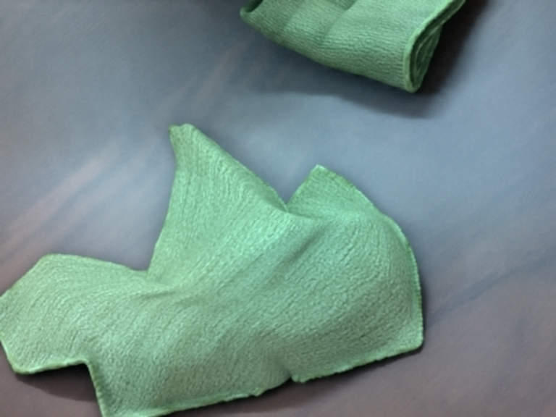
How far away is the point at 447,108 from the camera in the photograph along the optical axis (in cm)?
61.0

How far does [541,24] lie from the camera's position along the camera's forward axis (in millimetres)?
634

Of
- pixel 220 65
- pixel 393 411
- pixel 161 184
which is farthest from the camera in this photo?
pixel 220 65

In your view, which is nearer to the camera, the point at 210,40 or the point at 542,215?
the point at 542,215

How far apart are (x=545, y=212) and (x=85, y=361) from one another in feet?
0.910

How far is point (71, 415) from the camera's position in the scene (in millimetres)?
541

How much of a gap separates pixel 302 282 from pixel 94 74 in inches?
10.57

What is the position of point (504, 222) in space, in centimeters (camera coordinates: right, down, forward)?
(13.2, 0.8, 55.5)

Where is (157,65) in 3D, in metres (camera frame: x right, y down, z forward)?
(-0.087, -0.103, 0.683)

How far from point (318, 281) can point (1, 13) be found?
388 millimetres

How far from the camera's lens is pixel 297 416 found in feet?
1.686

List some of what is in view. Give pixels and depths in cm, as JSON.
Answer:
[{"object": "green crumpled cloth", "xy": [261, 286], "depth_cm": 51.2}]

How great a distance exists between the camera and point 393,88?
62.8 cm

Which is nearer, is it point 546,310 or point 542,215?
point 546,310

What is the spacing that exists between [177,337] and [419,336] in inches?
5.21

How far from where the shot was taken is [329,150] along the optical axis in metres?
0.610

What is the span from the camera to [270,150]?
24.39 inches

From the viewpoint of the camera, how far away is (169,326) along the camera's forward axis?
522 millimetres
